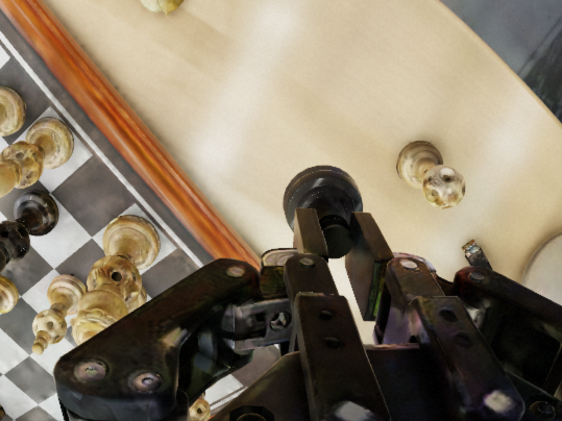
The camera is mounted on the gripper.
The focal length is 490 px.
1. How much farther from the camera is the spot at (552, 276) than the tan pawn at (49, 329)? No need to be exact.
About 2 inches.
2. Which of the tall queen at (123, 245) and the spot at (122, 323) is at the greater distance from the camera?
The tall queen at (123, 245).
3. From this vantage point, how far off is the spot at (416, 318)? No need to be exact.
About 4 inches.
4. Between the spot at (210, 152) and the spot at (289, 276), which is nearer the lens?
The spot at (289, 276).
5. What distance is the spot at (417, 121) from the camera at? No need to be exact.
About 12 inches.
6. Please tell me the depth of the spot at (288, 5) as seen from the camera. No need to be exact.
About 11 inches.
